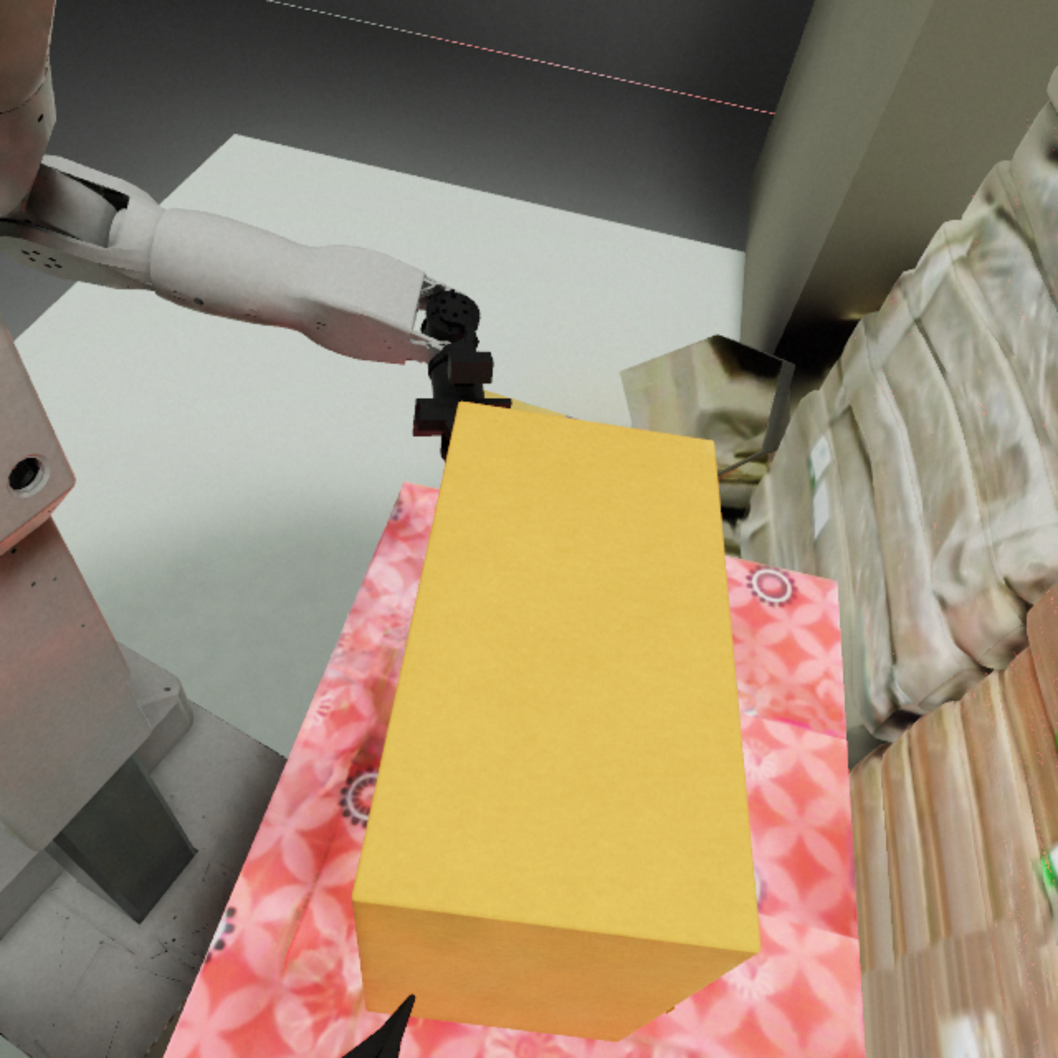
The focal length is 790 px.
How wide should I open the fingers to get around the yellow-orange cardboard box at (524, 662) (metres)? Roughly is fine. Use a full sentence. In reality, the yellow-orange cardboard box at (524, 662) is 0.23 m wide.
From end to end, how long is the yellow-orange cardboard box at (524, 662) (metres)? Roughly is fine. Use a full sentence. The actual length of the yellow-orange cardboard box at (524, 662) is close to 0.50 m.
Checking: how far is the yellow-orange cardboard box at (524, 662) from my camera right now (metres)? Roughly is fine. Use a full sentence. From where the picture was taken, the yellow-orange cardboard box at (524, 662) is about 0.54 m away.
